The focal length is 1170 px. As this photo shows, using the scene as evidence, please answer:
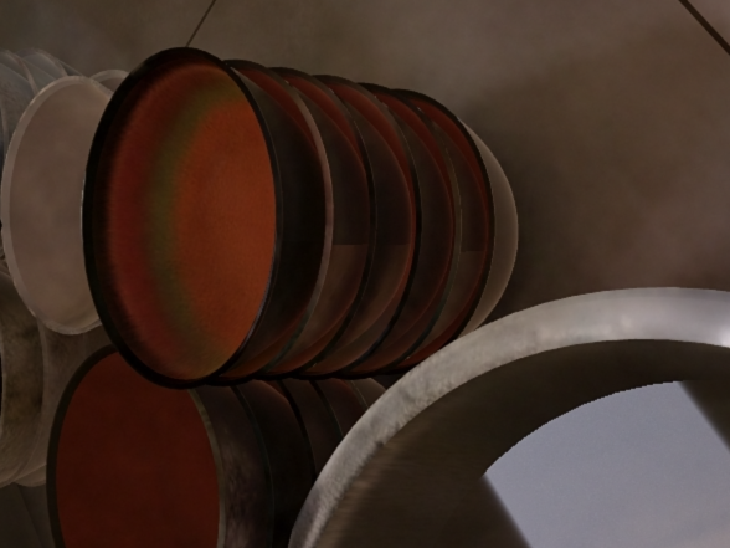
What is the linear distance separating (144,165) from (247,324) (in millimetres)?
81

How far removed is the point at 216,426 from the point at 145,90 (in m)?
0.131

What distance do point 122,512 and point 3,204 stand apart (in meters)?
0.187

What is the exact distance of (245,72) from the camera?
1.441 ft

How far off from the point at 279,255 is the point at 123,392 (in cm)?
15.9

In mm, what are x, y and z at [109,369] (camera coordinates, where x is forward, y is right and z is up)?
(497, -109, -41)

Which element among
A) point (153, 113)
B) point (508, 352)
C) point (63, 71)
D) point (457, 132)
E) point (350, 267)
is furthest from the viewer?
point (63, 71)

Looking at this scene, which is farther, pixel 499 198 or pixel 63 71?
pixel 63 71

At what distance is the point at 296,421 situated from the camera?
48.2 cm

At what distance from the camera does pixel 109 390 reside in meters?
0.507

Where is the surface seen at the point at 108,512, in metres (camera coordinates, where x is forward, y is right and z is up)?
(0.518, -0.114, -0.106)

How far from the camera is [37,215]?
2.021 ft

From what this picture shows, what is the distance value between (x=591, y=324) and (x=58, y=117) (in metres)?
0.340

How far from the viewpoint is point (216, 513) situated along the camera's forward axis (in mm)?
498

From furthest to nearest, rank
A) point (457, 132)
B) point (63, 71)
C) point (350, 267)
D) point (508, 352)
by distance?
point (63, 71), point (457, 132), point (350, 267), point (508, 352)

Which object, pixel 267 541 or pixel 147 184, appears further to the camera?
pixel 147 184

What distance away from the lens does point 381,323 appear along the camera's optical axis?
1.580 feet

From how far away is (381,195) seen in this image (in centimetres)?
42.0

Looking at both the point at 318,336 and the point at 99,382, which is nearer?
the point at 318,336

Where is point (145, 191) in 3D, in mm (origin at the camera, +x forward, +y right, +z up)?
(473, -88, 33)

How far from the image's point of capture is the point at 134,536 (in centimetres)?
51.6

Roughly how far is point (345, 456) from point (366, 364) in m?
0.061

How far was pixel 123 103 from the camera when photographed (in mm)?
452
